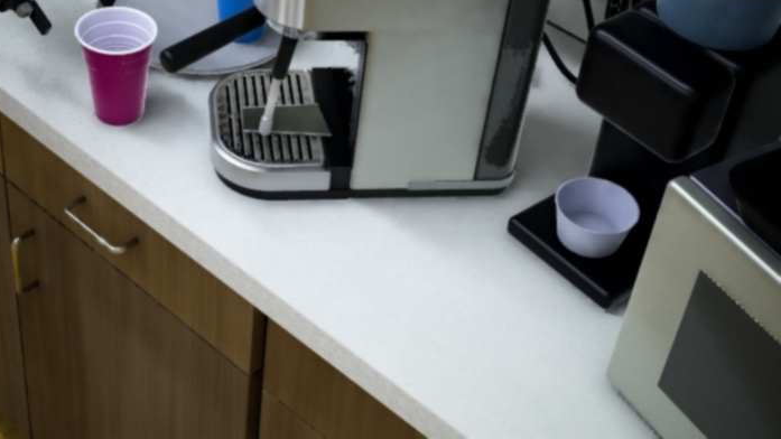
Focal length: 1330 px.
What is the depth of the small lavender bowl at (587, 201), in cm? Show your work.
Physical size ≈ 8.5 cm
Edge pixels: (556, 217), (638, 217)
Apparent size = 638 − 556 = 82 px
Depth = focal length × physical size / apparent size = 1330 × 8.5 / 82 = 137.9 cm
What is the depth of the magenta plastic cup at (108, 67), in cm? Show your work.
Physical size ≈ 13.3 cm
Edge pixels: (99, 120), (120, 6)
Apparent size = √((120 − 99)² + (120 − 6)²) = 116 px
Depth = focal length × physical size / apparent size = 1330 × 13.3 / 116 = 152.5 cm
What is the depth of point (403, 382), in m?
1.282
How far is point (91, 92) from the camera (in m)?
1.518
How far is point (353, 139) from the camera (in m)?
1.422
